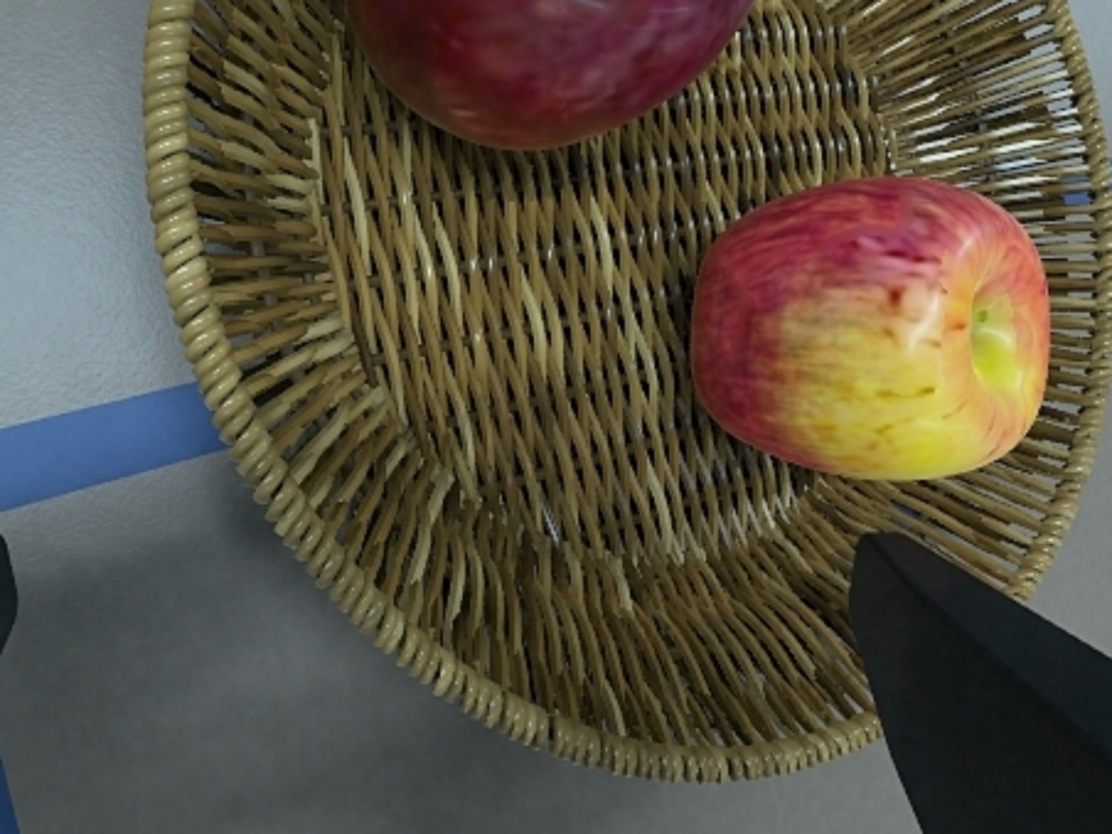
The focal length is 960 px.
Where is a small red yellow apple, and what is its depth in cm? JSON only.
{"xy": [899, 365], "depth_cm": 18.0}
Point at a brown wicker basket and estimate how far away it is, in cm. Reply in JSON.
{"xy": [466, 350], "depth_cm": 21.8}
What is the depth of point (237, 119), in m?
0.17
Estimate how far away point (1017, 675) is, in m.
0.07
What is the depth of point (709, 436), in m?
0.24
